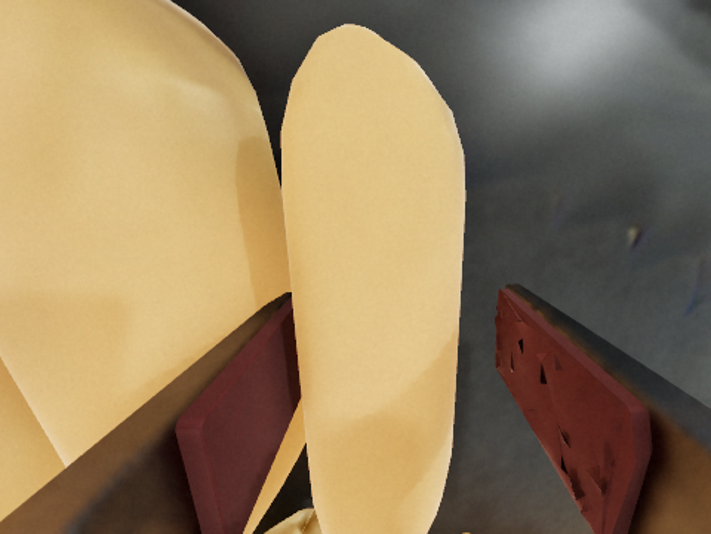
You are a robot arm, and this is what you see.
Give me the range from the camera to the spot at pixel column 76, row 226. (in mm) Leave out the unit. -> 48
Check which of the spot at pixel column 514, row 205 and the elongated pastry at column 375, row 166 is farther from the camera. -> spot at pixel column 514, row 205
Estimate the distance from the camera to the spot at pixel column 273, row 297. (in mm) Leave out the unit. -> 73
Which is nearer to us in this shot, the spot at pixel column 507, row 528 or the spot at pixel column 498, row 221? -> spot at pixel column 498, row 221
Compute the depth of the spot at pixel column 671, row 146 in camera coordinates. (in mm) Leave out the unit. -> 93
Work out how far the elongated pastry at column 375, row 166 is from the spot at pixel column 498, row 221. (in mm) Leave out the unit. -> 67
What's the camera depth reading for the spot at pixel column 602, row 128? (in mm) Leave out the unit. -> 90
